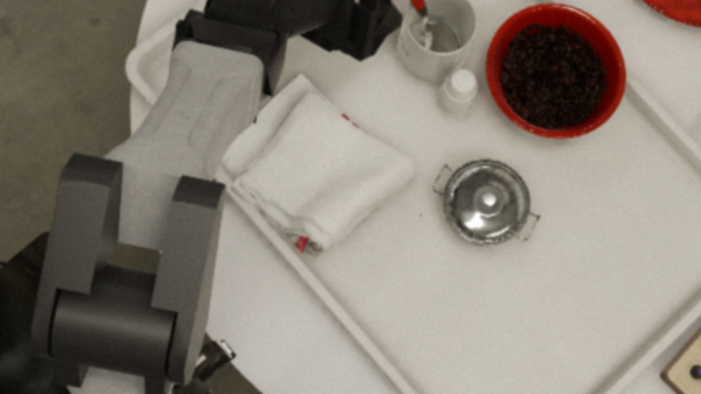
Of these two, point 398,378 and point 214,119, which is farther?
point 398,378

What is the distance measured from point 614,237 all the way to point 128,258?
3.301 ft

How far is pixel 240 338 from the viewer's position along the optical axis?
117.8 centimetres

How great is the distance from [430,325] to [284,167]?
0.784 feet

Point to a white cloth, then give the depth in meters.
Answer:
(341, 167), 1.186 meters

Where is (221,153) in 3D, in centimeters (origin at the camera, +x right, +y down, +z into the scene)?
(-8.8, -3.0, 73.7)

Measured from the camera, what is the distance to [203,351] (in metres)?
0.98

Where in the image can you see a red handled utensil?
(446, 41)

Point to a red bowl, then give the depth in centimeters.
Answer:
[613, 68], 120.6 centimeters

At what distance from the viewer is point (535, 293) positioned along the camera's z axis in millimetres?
1193

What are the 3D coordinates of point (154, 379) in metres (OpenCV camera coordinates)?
(-0.115, 0.108, 0.641)

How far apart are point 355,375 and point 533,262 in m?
0.24

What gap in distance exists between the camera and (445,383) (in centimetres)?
117.0

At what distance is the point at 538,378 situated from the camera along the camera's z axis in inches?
46.17

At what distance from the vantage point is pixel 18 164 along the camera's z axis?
6.438ft

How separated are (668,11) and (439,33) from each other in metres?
0.28

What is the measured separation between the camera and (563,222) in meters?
1.21

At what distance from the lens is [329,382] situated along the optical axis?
1171mm
